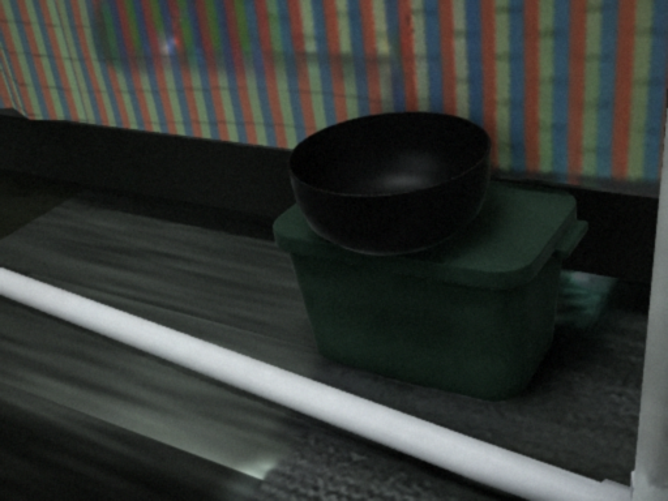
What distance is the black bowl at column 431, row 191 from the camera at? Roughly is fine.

Roughly 27 inches from the viewpoint.

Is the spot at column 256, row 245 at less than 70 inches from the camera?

yes

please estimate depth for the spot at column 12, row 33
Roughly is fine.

About 44 inches from the camera.

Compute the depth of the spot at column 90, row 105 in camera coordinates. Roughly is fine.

The spot at column 90, row 105 sits about 43 inches away.

